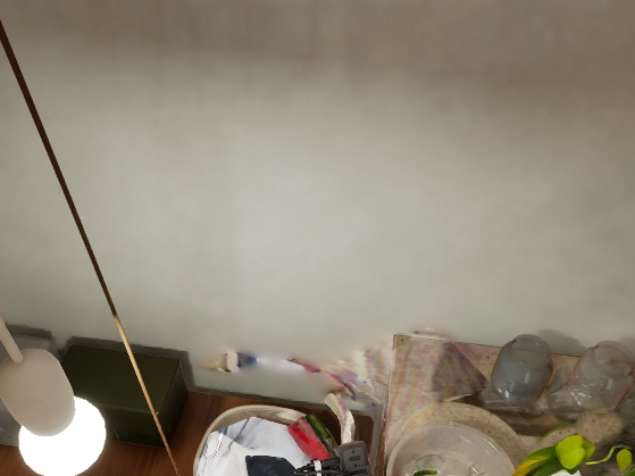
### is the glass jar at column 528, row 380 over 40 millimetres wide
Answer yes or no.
yes

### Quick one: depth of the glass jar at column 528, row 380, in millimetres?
~1184 millimetres

